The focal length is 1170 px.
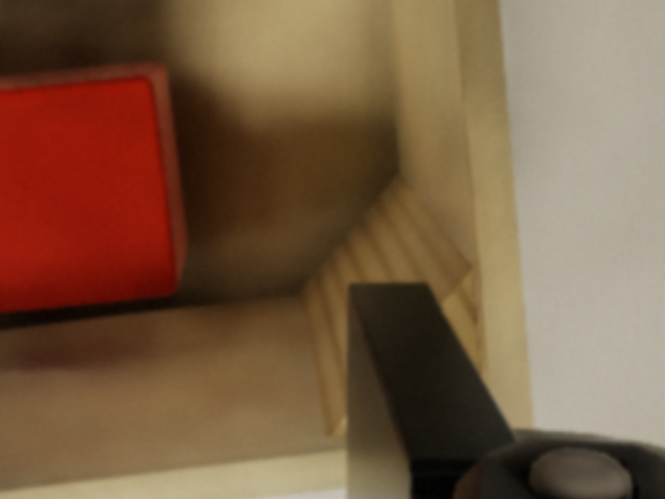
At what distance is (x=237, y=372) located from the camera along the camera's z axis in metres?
0.151

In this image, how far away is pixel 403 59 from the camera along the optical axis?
0.160 m

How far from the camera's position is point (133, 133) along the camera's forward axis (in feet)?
0.480

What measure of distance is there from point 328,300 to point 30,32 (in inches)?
2.34

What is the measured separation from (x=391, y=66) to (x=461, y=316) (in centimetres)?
5.9

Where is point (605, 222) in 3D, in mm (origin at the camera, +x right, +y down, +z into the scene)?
(43, -4, 188)

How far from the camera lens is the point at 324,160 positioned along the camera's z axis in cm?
17.9

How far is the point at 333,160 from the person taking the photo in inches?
7.04

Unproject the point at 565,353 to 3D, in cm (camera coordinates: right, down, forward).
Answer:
(3.7, 1.7, 19.2)

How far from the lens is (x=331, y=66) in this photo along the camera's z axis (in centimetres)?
17.6

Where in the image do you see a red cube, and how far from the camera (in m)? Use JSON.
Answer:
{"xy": [54, 210], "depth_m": 0.147}

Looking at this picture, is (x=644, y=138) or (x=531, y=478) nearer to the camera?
(x=531, y=478)

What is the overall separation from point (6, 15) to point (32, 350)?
0.050 metres

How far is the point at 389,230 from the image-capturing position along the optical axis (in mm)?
164

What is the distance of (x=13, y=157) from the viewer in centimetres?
14.5

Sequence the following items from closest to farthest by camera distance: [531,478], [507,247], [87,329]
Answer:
1. [531,478]
2. [507,247]
3. [87,329]

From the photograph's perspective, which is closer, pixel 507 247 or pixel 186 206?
pixel 507 247
